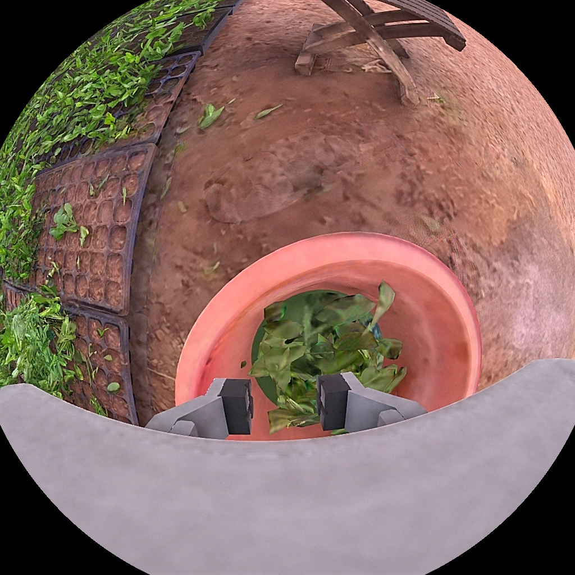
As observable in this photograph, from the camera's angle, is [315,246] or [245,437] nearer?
[315,246]

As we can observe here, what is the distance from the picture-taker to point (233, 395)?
67 millimetres

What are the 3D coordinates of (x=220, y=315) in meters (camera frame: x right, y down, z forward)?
(-0.033, 0.014, 0.104)

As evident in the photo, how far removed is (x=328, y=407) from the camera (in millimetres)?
68

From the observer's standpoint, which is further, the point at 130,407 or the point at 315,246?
the point at 130,407

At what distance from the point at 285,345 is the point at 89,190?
1.365 ft

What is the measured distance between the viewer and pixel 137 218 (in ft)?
0.854

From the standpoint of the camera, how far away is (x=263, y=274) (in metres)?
0.105

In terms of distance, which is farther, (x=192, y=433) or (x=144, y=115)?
(x=144, y=115)

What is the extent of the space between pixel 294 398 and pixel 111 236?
34.4cm

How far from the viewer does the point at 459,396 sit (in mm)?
122

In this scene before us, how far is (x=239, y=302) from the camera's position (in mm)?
105

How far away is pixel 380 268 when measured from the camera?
0.120 meters

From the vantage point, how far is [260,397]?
223mm

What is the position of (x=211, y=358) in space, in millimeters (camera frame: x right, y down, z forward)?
(-41, 38, 108)

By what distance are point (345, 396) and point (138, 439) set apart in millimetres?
64

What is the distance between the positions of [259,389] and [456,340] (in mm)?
205
